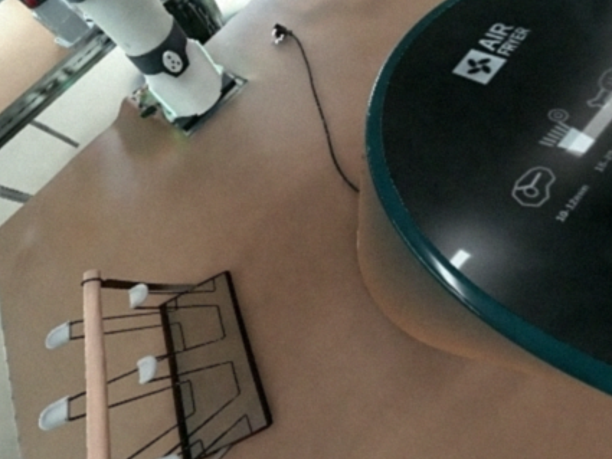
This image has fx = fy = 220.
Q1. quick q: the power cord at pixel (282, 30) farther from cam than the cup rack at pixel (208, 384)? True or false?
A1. true

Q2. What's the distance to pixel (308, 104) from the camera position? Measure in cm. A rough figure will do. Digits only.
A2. 46

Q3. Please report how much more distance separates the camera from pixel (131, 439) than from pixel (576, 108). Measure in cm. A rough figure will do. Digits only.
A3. 27

